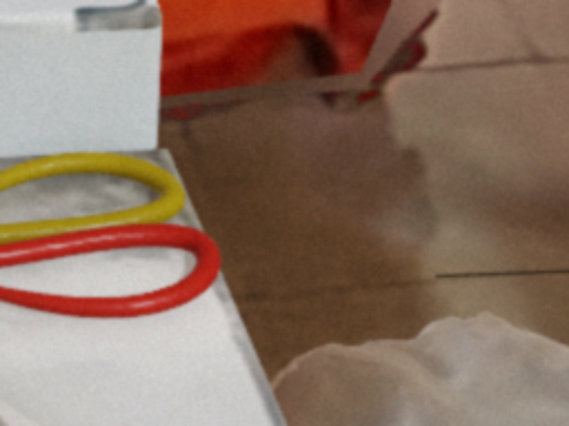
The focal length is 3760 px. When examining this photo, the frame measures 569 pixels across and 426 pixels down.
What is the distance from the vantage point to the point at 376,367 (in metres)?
2.23

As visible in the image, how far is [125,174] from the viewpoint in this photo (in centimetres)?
128.4

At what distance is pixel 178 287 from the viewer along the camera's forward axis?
1219 millimetres

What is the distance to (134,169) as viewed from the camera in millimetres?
1282

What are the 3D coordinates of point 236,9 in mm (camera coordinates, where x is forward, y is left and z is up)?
(2875, 36, 156)

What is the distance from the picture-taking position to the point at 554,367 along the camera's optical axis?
2.27m

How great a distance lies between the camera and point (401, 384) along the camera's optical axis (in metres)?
2.23

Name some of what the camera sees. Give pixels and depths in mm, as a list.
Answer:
- scissors (63, 231): 1247 mm

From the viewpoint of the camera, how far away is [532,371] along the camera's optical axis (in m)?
2.27

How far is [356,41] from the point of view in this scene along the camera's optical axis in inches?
114.57

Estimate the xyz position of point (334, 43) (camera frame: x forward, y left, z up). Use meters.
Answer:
(2.907, -0.039, 0.131)
